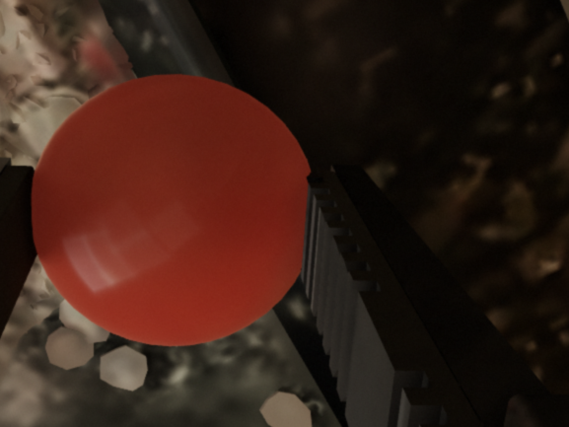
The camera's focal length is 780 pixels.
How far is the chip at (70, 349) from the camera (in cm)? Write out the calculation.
Physical size ≈ 1.2 cm
Edge pixels: (46, 341), (91, 357)
Size in the image = sqrt((91 - 46)^2 + (357 - 341)^2) = 48 px
Distance from the camera = focal length * physical size / size in the image = 780 * 1.2 / 48 = 19.5 cm
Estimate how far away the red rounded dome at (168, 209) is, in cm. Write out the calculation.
Physical size ≈ 3.2 cm
Edge pixels: (156, 345), (180, 74)
Size in the image = sqrt((180 - 156)^2 + (345 - 74)^2) = 272 px
Distance from the camera = focal length * physical size / size in the image = 780 * 3.2 / 272 = 9.2 cm
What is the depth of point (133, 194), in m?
0.085
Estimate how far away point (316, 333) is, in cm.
19.7
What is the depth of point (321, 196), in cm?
8.6
